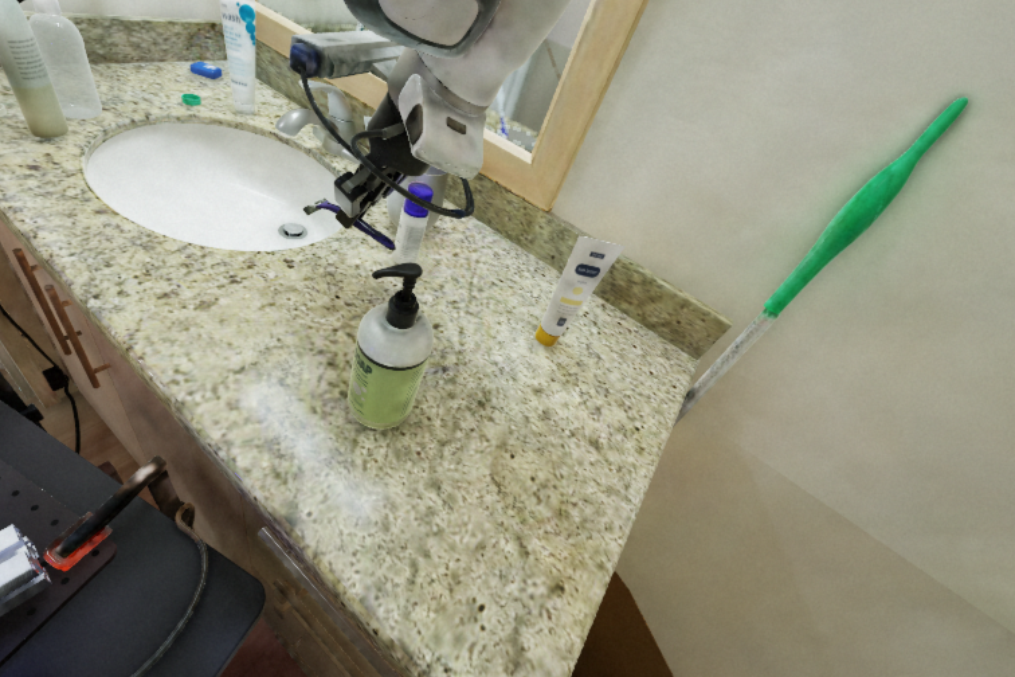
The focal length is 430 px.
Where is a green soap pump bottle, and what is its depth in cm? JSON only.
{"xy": [384, 379], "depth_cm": 37.3}
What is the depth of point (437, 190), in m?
0.635
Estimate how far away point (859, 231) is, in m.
0.462
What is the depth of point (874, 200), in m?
0.446
